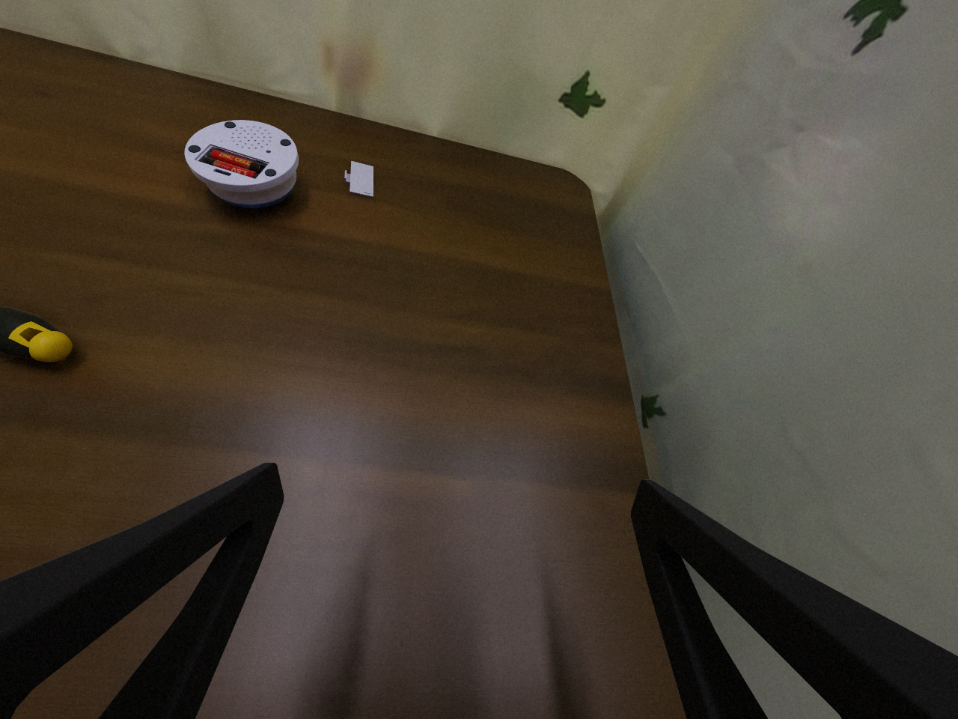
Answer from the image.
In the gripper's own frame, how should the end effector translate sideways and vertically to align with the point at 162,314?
Left: 23.3cm; down: 1.7cm.
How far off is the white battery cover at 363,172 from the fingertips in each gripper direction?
Left: 12.3cm; up: 7.8cm; forward: 38.8cm.
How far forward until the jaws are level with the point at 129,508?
7.9cm.
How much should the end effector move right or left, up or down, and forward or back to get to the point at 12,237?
Left: 35.2cm; up: 3.4cm; forward: 22.2cm.
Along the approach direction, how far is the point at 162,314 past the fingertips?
19.1cm.
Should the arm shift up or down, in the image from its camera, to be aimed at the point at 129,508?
Down.
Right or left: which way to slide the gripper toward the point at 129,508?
Left.
